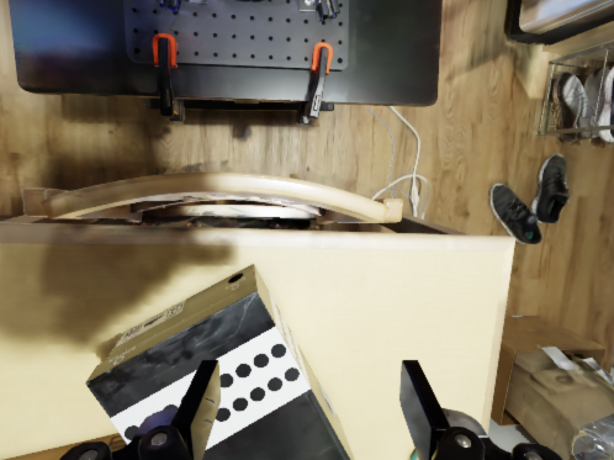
depth reading for the dark grey shoe at x=551, y=175 = 5 ft
estimated depth of point x=395, y=159 = 5 ft
depth margin the pale shoe at x=580, y=111 over the wooden chair at x=98, y=205 = 3 ft
estimated depth of point x=514, y=193 = 5 ft
farther from camera (point x=515, y=270 vs point x=566, y=85) = point x=515, y=270
sensor-to-point x=555, y=264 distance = 5 ft
point x=190, y=169 depth from viewpoint = 4 ft
est. distance the wooden chair at x=98, y=205 to point x=515, y=270 = 6 ft
